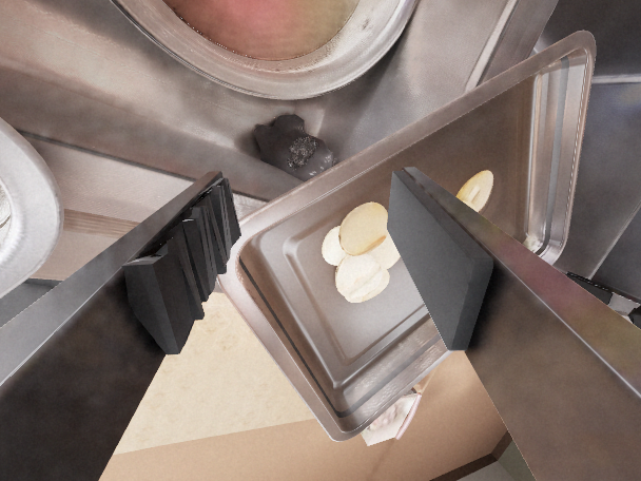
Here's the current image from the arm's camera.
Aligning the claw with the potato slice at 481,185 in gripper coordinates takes 16 cm right and 6 cm down.
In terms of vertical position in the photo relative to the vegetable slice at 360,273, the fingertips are further up.
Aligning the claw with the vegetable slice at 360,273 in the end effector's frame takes 4 cm right and 11 cm down.
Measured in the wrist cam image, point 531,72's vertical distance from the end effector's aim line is 4 cm up.
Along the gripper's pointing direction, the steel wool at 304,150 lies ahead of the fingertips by 31 cm.
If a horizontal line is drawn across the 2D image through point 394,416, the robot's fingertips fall above it.
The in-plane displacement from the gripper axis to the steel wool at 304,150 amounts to 1 cm left and 5 cm down.
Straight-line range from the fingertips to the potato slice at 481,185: 25 cm.
